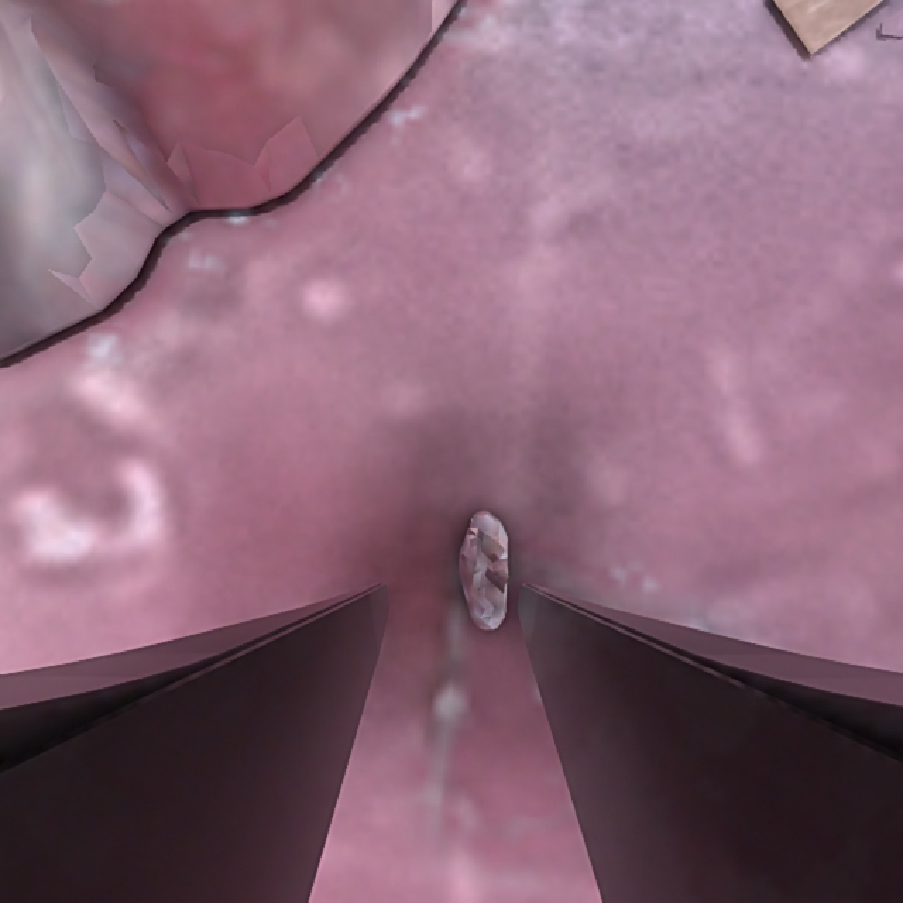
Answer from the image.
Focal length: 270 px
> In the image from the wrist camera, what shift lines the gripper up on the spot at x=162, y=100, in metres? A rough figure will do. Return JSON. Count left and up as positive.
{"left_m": 0.10, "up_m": 0.15}
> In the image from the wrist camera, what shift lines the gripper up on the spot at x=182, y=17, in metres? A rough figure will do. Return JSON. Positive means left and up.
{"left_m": 0.09, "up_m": 0.18}
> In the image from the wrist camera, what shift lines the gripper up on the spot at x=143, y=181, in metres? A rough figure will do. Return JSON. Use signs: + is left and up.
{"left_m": 0.11, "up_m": 0.13}
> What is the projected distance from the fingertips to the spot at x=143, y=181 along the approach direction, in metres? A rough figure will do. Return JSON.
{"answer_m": 0.06}
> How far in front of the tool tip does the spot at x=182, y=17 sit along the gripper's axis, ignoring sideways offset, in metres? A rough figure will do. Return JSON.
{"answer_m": 0.08}
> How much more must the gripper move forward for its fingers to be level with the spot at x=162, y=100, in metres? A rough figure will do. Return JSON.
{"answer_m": 0.07}
